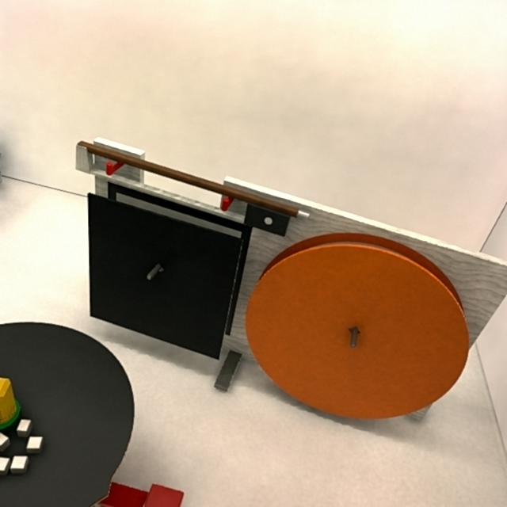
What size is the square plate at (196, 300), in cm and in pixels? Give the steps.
Real span ≈ 14.0 cm
Endpoints: (88, 256), (231, 299)
Span in pixels = sqrt((231 - 88)^2 + (299 - 256)^2) = 149 px
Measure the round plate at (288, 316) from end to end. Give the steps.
Real span ≈ 18.8 cm
Endpoints: (247, 304), (467, 359)
Span in pixels = sqrt((467 - 247)^2 + (359 - 304)^2) = 227 px
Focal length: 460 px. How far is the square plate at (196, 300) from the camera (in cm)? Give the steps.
Distance from the camera = focal length * real span / span in pixels = 460 * 14.0 / 149 = 43.2 cm
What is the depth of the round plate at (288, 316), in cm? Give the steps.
Distance from the camera = focal length * real span / span in pixels = 460 * 18.8 / 227 = 38.1 cm
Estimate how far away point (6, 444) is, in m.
0.285
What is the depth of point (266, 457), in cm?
41.8
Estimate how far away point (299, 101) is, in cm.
56.5
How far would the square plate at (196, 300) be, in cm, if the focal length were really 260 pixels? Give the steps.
Distance from the camera = focal length * real span / span in pixels = 260 * 14.0 / 149 = 24.4 cm
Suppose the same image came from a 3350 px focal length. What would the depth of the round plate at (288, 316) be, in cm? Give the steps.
Distance from the camera = focal length * real span / span in pixels = 3350 * 18.8 / 227 = 277.4 cm
